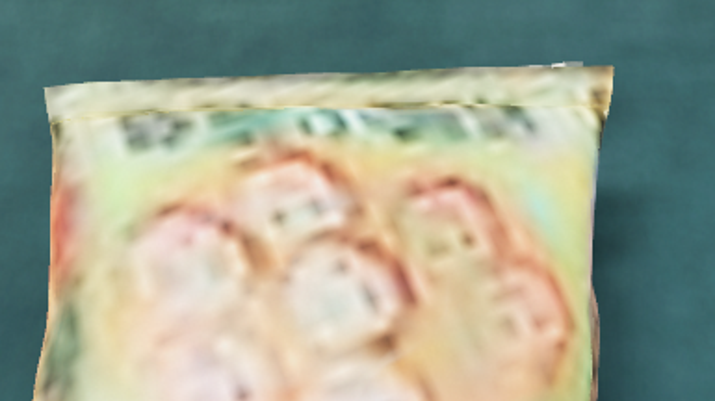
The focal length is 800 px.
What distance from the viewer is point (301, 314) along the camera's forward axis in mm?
112

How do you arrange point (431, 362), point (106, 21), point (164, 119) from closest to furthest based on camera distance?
point (431, 362), point (164, 119), point (106, 21)

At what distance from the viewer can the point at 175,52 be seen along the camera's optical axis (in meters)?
0.191

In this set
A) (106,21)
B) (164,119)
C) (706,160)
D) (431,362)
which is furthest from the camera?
(106,21)

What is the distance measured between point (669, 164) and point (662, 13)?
41 millimetres

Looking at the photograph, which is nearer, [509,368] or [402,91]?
[509,368]

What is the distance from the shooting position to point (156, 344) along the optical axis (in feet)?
0.363

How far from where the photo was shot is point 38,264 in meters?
0.170

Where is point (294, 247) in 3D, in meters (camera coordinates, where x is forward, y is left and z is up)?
(0.116, 0.009, -0.007)

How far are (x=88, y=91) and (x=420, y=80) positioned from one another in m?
0.058

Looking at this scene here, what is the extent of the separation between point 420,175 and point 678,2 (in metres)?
0.108

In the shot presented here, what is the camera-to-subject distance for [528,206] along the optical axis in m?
0.122

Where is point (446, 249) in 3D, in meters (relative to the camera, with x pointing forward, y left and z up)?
(0.117, -0.013, -0.007)

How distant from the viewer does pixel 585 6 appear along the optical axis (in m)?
0.193

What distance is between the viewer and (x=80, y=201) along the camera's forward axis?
12.4 centimetres

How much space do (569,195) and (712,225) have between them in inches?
2.36

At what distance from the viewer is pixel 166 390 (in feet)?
0.353

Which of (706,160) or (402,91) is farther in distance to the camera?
(706,160)

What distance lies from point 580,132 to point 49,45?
0.130 metres

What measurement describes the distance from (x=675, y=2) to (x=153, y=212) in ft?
0.458

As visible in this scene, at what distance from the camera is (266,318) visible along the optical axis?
111mm

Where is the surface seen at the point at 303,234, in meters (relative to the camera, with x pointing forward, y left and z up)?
(0.116, 0.008, -0.005)
